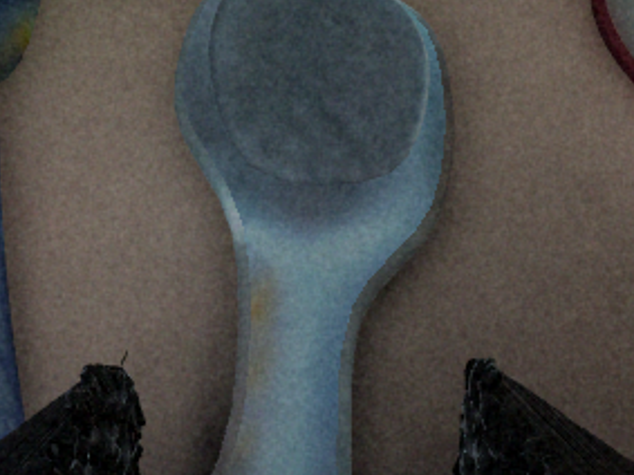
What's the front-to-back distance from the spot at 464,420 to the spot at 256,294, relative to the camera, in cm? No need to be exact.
5
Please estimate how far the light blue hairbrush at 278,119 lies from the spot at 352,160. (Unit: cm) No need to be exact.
2
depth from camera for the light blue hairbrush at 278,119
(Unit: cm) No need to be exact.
14
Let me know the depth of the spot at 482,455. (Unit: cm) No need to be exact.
8
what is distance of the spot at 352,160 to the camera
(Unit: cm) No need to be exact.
14
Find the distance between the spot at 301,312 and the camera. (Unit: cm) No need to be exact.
14
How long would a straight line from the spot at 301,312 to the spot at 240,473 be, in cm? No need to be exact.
4
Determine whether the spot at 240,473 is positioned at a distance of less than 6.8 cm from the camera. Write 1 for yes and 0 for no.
0
